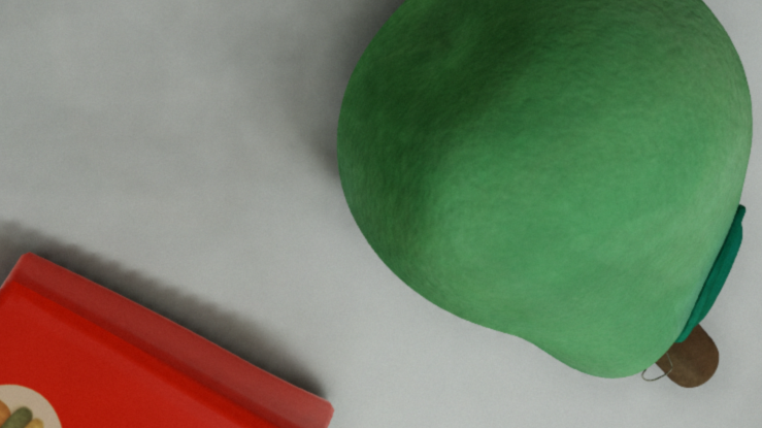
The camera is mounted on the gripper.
- How far past the fingertips, in the pointing direction, is the green pear at [610, 145]? Roughly is fine.
- 5cm
- How far does the camera sit from the surface at [590, 131]? Roughly is fine.
- 14cm
- Aligning with the green pear at [610, 145]. Lateral correction? Vertical correction? Roughly is fine.
- 4cm right, 1cm up
- How far apart sideways are the gripper tips and the surface at [590, 131], and in what direction? Roughly is fine.
- 4cm right
- Quick one: in the hand's frame, is the surface at [590, 131] up or down from the tool line, and how far? Roughly is fine.
- 1cm up
